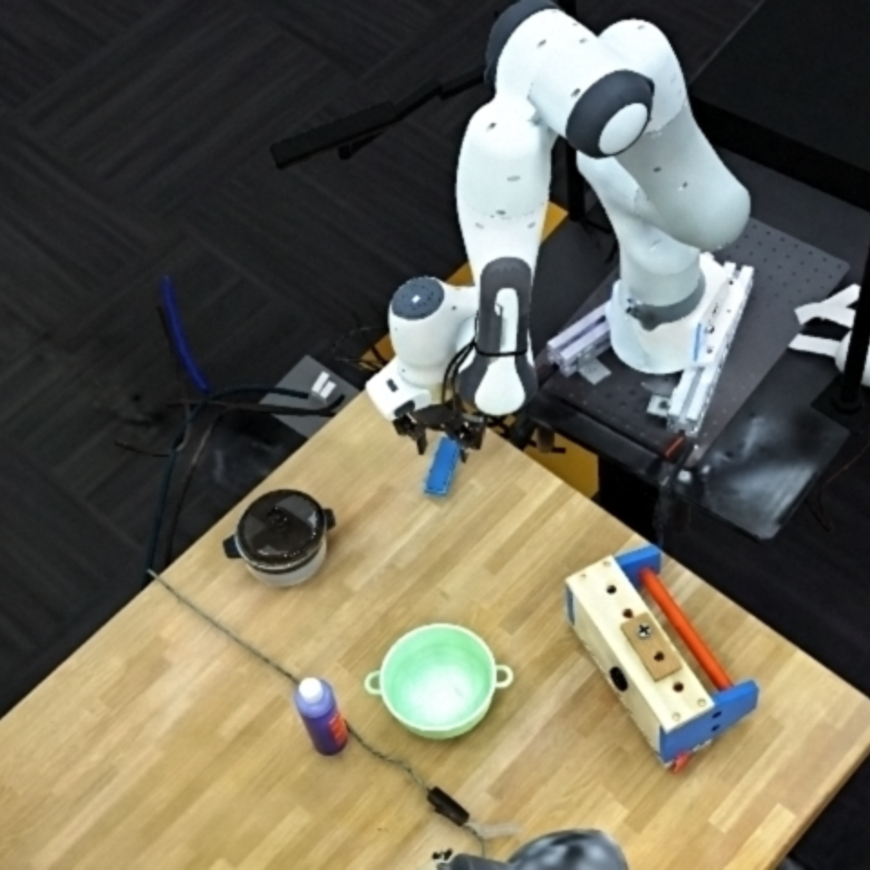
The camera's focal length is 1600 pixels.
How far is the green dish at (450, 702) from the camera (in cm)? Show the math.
True size ≈ 15.4 cm
Edge pixels: (400, 721), (479, 638)
Apparent size = √((479 - 400)² + (721 - 638)²) = 115 px
Depth = focal length · true size / apparent size = 1600 · 15.4 / 115 = 214.3 cm
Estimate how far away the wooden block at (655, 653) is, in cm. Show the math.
True size ≈ 9.1 cm
Edge pixels: (632, 618), (669, 675)
Apparent size = √((669 - 632)² + (675 - 618)²) = 68 px
Depth = focal length · true size / apparent size = 1600 · 9.1 / 68 = 214.1 cm
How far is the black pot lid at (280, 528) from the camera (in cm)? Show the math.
True size ≈ 12.2 cm
Edge pixels: (239, 528), (326, 528)
Apparent size = 326 - 239 = 87 px
Depth = focal length · true size / apparent size = 1600 · 12.2 / 87 = 224.4 cm
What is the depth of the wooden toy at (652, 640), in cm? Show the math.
True size ≈ 27.0 cm
Edge pixels: (599, 560), (716, 735)
Apparent size = √((716 - 599)² + (735 - 560)²) = 211 px
Depth = focal length · true size / apparent size = 1600 · 27.0 / 211 = 204.7 cm
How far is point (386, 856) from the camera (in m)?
2.035
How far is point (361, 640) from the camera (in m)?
2.211
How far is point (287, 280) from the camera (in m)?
3.589
